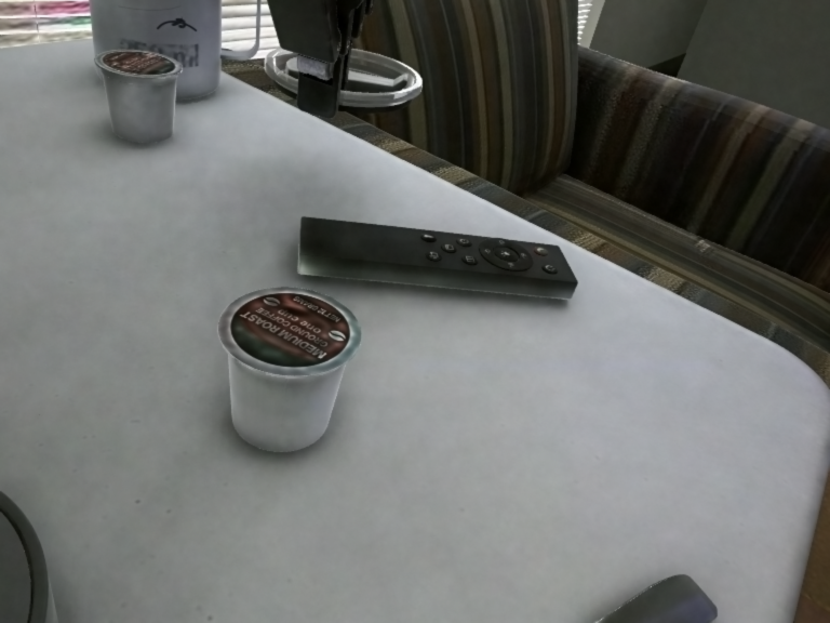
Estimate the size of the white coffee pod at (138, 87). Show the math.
True span ≈ 6.0 cm
Endpoints: (138, 49), (138, 142)
Apparent span = 142 - 49 = 93 px
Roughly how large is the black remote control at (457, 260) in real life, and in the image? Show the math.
True span ≈ 15.0 cm
Endpoints: (298, 245), (573, 272)
Apparent span = √((573 - 298)² + (272 - 245)²) = 276 px
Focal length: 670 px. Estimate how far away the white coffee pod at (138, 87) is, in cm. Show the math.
Depth = focal length × true span / apparent span = 670 × 6.0 / 93 = 43.2 cm
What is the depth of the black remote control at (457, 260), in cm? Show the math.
Depth = focal length × true span / apparent span = 670 × 15.0 / 276 = 36.4 cm
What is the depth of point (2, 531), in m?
0.17
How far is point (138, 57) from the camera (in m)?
0.42
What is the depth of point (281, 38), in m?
0.30
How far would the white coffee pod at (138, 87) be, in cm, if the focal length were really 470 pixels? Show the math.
Depth = focal length × true span / apparent span = 470 × 6.0 / 93 = 30.3 cm
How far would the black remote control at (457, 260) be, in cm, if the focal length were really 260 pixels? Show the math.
Depth = focal length × true span / apparent span = 260 × 15.0 / 276 = 14.1 cm
